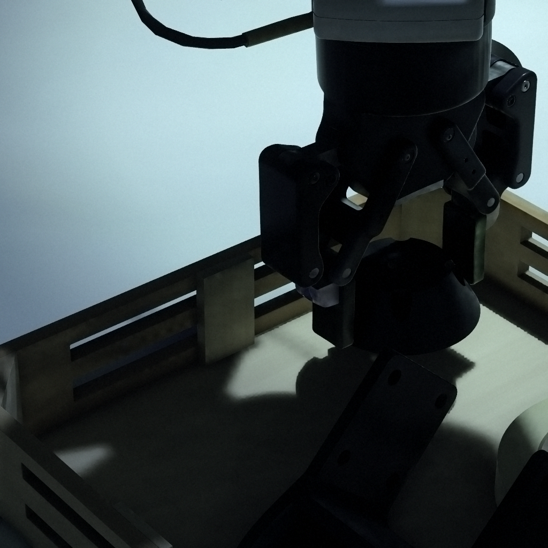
The camera is separated from the black bracket at 415,407 by 74.1 cm.
The spot at 208,496 sits 78.1 cm from the camera.
The camera sees the spot at 200,435 at a depth of 81.7 cm.
The spot at 386,428 appears at a camera distance of 73.3 cm.
The distance separating the spot at 457,481 and the black bracket at 415,407 is roughly 6.5 cm.
